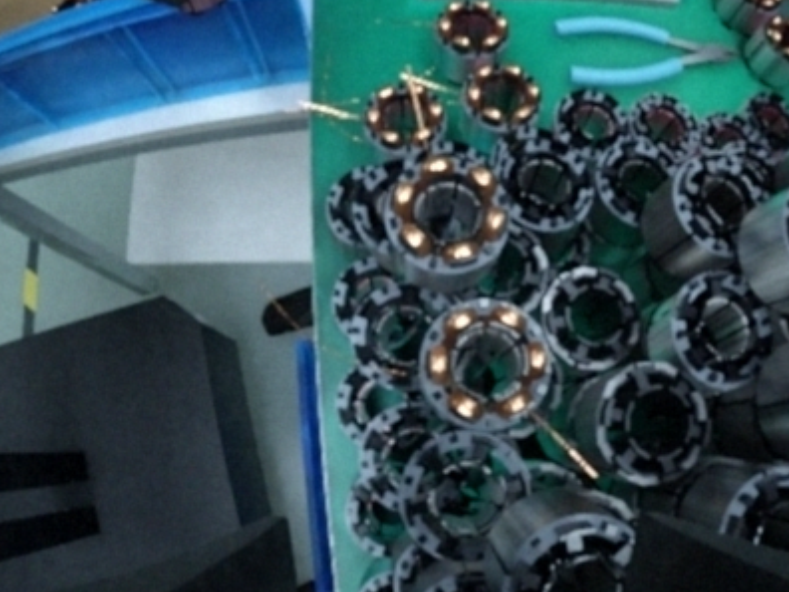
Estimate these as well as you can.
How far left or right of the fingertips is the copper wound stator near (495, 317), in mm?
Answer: Right by 12 mm.
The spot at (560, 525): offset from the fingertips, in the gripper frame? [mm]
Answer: Right by 24 mm, down by 19 mm, forward by 36 mm.
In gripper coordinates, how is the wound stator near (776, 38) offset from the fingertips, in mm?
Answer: Right by 191 mm, up by 153 mm, forward by 223 mm.
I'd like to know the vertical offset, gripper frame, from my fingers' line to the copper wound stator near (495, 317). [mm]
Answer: Up by 18 mm.
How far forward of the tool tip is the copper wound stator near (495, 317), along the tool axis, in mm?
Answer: 83 mm.
